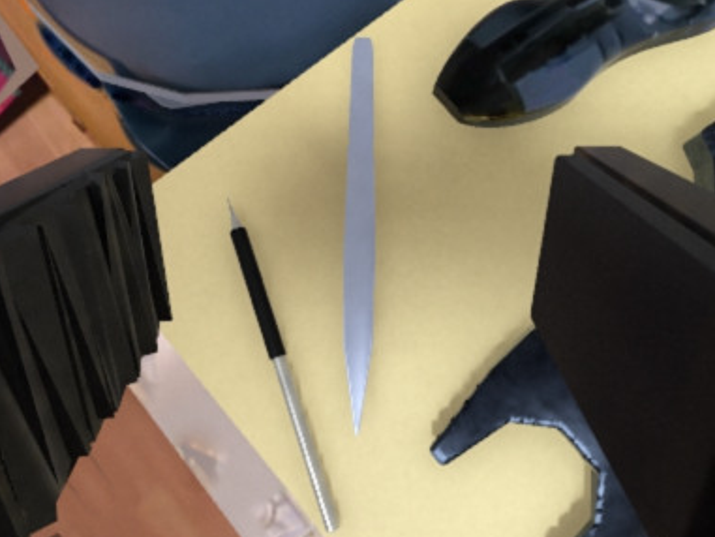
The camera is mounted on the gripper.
The range from the camera to the silver straight tweezers at (361, 70) is 0.22 m.
In camera coordinates, the point at (674, 4) has a depth of 0.20 m.
Along the camera's viewing axis, the point at (513, 15) is 0.20 m out.
Looking at the point at (548, 303) and the point at (471, 62), what sits nearer the lens is the point at (548, 303).
From where the picture was taken, the point at (473, 96) is about 0.20 m away.
The scene depth at the point at (121, 188) is 0.07 m.
